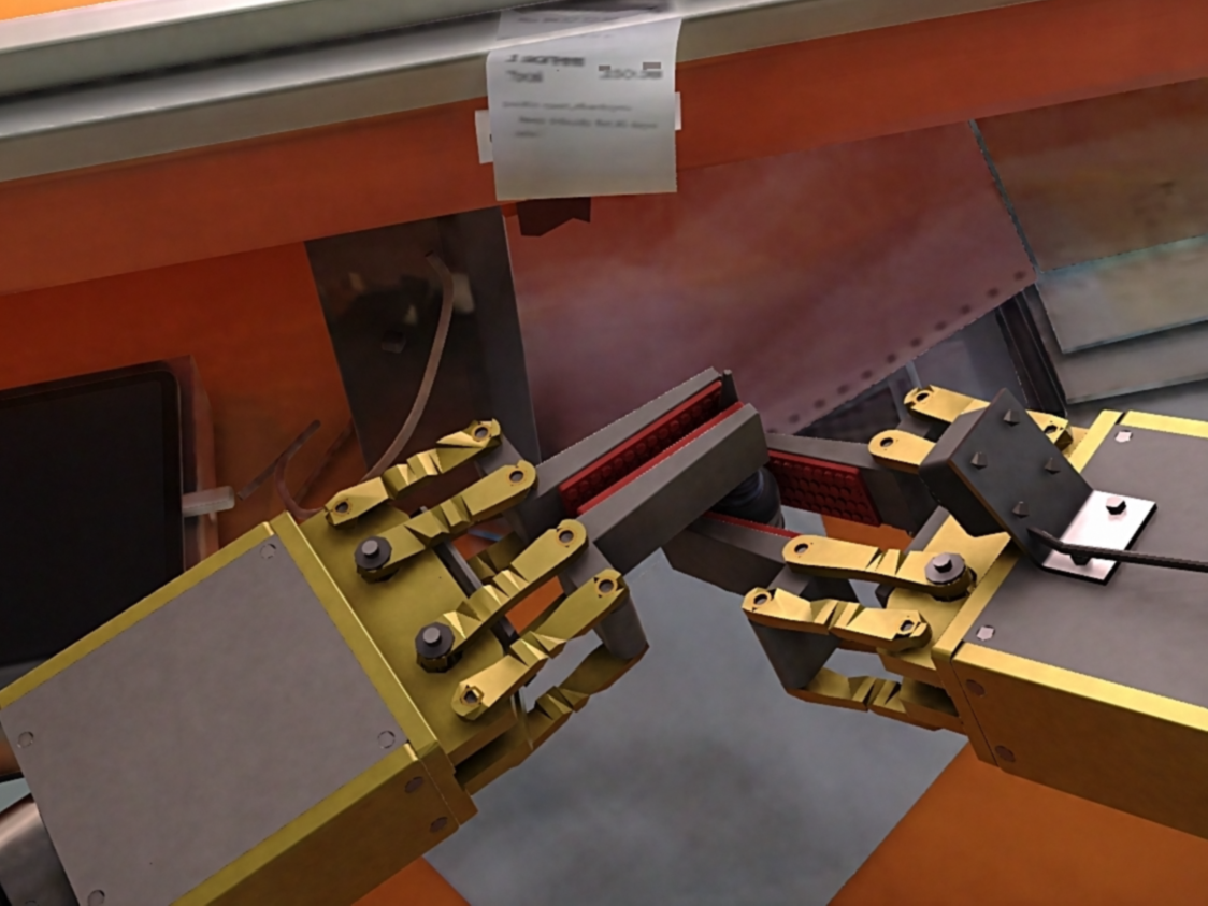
Is the white receipt at [576, 106] small enough across to fit a 0.03 m opening? no
Estimate the distance that separates the white receipt at [576, 106] and the long grey rail at [166, 18]. Report lengths in m. No need to be exact. 0.13
Guess how far the white receipt at [576, 106] is from the lens. Report lengths in m. No need to be exact. 0.54
